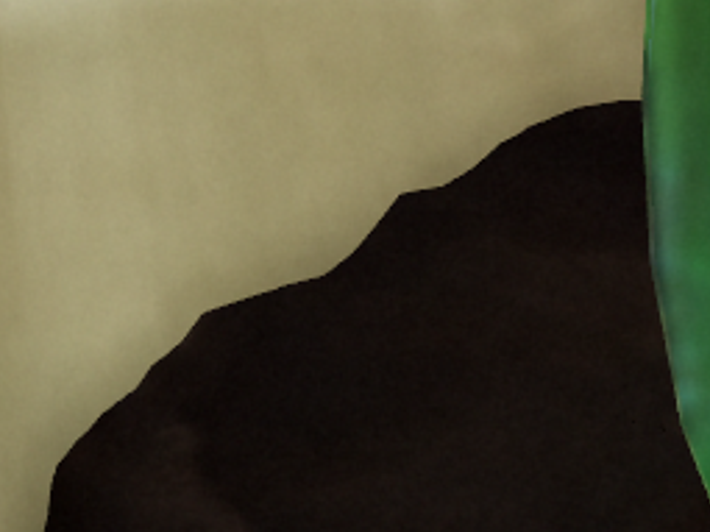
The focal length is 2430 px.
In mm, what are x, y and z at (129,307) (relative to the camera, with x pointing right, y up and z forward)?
(-37, -7, 403)

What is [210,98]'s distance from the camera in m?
0.432

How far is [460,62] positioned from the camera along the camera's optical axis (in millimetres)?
433

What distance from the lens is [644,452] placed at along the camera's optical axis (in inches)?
12.71

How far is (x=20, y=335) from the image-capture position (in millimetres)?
401

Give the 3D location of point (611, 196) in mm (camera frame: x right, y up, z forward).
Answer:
(39, 11, 374)

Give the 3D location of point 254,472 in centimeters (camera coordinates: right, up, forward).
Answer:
(-1.4, -2.9, 34.1)

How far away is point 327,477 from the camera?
1.108ft

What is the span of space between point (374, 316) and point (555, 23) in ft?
0.339

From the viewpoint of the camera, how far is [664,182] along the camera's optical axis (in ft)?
0.761

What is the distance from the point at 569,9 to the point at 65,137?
93 mm

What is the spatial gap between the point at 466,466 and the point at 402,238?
5.4cm

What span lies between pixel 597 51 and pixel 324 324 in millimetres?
102

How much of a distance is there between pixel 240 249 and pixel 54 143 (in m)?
0.043

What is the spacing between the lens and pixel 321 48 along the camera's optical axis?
0.438 meters

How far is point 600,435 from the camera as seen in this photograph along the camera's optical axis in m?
0.326

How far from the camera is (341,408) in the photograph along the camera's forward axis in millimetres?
346
